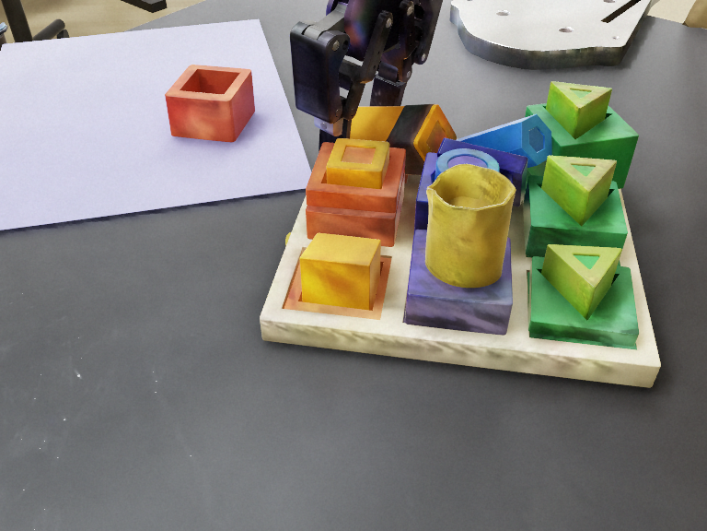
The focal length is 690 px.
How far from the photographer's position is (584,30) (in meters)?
0.673

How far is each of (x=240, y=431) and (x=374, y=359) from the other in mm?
82

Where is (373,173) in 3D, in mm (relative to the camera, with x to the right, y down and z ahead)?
(12, -54, 409)

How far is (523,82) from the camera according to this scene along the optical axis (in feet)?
2.076

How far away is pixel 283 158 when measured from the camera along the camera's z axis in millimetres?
533

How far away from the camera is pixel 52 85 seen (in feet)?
2.067

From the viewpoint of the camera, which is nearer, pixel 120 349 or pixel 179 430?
pixel 179 430

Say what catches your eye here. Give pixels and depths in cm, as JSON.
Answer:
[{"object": "red hollow block", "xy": [212, 101], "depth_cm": 52.9}, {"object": "green block", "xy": [546, 320], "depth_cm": 36.5}, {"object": "golden yellow cylinder", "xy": [464, 196], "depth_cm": 36.6}, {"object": "yellow-green triangular peg", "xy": [585, 109], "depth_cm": 43.9}, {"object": "yellow block", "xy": [365, 169], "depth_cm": 41.0}, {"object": "yellow-green block", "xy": [580, 268], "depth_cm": 36.4}]

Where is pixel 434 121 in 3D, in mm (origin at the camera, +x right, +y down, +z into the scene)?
(53, -94, 453)

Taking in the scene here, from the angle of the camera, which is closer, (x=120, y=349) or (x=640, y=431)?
(x=640, y=431)

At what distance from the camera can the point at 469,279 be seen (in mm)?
358

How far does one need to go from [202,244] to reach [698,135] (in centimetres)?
40.3

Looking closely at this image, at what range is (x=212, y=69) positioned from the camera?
22.31 inches

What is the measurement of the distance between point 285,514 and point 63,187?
314 millimetres

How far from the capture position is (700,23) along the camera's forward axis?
72.3cm

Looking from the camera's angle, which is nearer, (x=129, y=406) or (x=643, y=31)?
(x=129, y=406)

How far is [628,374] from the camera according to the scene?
1.175 feet

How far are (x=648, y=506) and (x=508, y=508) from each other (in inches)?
2.49
